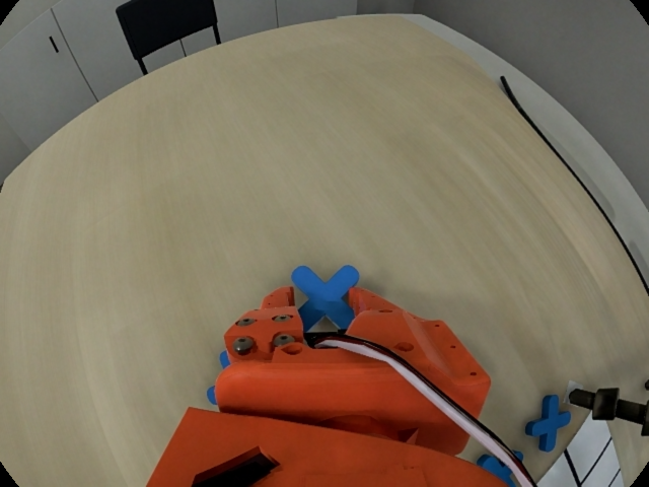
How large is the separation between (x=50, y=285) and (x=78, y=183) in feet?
0.431

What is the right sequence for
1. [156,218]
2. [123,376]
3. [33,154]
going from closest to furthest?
[123,376]
[156,218]
[33,154]

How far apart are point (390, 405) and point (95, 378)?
8.78 inches

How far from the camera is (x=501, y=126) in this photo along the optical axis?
26.6cm

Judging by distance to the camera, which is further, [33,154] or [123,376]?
[33,154]

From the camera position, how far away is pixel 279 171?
0.724 feet

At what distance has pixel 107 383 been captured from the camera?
0.450ft

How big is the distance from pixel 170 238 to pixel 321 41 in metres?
0.387

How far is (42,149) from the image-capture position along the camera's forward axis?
27.1 centimetres

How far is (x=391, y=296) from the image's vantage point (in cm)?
17.3

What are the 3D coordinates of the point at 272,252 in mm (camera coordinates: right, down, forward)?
(-37, 6, 187)

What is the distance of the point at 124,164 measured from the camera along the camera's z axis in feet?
0.762

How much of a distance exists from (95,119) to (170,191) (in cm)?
28.1

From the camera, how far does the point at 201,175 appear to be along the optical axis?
221mm

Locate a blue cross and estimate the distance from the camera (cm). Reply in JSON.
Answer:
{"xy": [322, 306], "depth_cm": 13.8}

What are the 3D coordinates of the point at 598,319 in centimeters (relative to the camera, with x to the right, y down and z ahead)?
(26.7, 7.3, 15.6)

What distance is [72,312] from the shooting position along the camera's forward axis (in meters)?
0.158

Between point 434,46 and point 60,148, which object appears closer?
point 60,148
